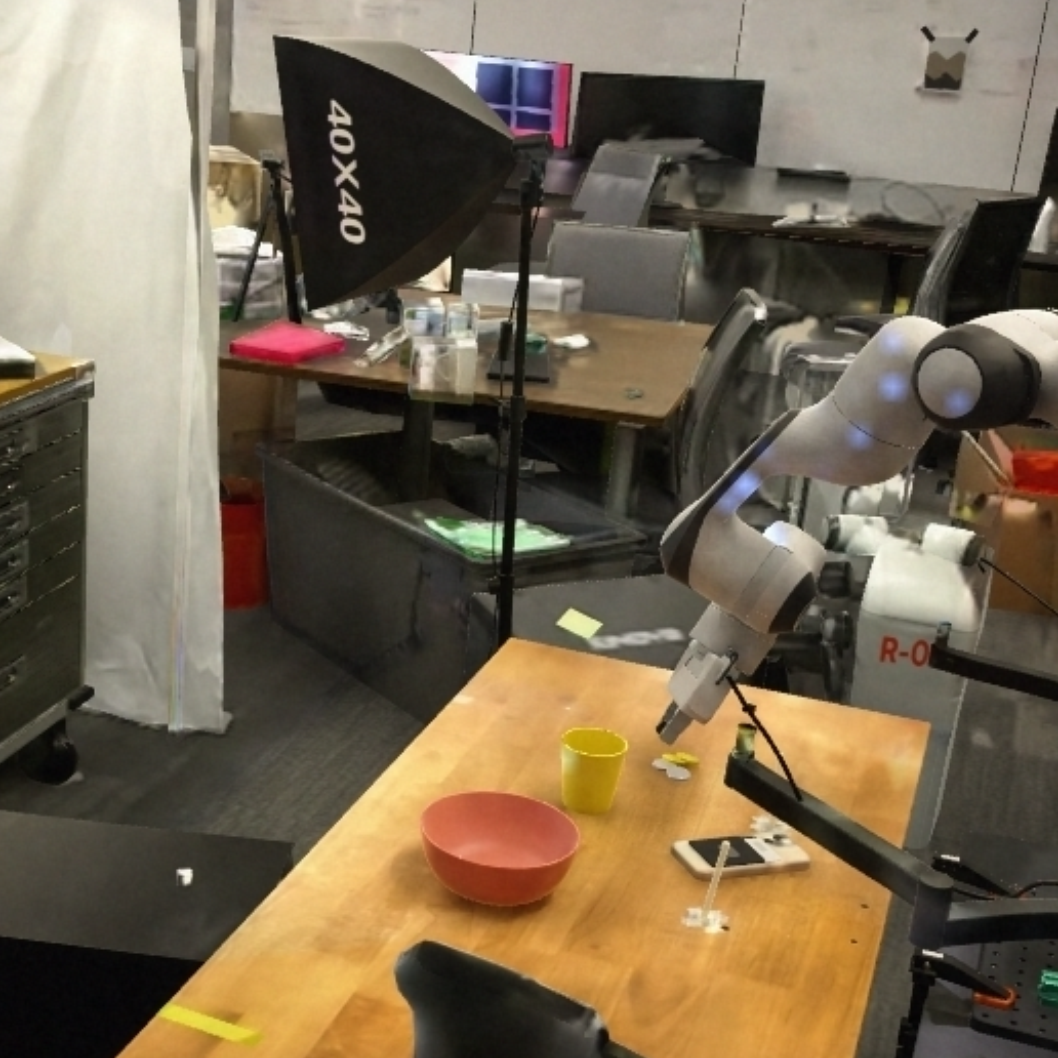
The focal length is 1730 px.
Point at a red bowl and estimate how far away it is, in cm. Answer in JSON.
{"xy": [489, 860], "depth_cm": 189.1}
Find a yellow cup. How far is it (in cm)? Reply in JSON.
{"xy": [603, 765], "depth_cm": 198.0}
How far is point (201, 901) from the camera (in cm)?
226.5
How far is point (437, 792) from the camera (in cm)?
204.6
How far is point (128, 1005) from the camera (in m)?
2.17
